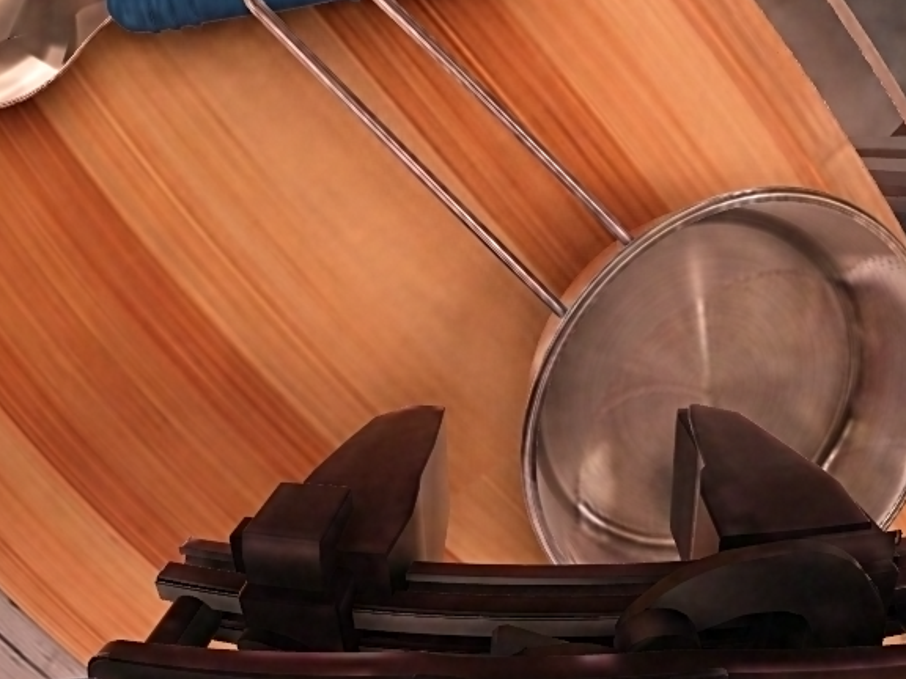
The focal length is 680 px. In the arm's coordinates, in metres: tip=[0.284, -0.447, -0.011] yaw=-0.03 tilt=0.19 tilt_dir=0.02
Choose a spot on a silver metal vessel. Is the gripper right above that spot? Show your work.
Silver metal vessel: pixel (733, 332)
Spot straight below the gripper: (530, 406)
Offset right in the picture: about 0.051 m
Offset up in the picture: about 0.012 m
Picture right, in the arm's axes = (cos(yaw), sin(yaw)) = (cos(-0.03), sin(-0.03)) = (1.000, -0.030)
Picture up, in the arm's axes = (-sin(yaw), cos(yaw)) = (0.030, 1.000)
Move = offset right * picture right + offset up * picture up = 0.051 * (1.000, -0.030) + 0.012 * (0.030, 1.000) = (0.051, 0.010) m
Target = tip + move = (0.284, -0.447) + (0.051, 0.010) = (0.335, -0.437) m
Distance to move = sqrt(0.051^2 + 0.010^2) = 0.052 m
Lined up (within 0.02 m)? 0.052 >= 0.02, so no
